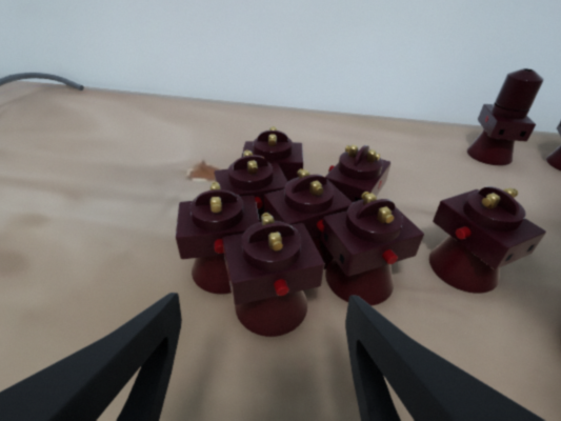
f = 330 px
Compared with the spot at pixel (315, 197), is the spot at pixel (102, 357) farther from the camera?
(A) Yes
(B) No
(B)
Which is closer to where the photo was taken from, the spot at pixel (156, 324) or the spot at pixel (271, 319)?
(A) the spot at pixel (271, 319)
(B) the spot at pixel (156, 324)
(B)
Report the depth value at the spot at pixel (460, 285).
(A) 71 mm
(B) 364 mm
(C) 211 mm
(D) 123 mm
(C)
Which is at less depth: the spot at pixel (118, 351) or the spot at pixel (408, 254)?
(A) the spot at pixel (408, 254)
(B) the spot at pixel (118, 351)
(B)
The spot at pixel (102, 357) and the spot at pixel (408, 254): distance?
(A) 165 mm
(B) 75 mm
(A)
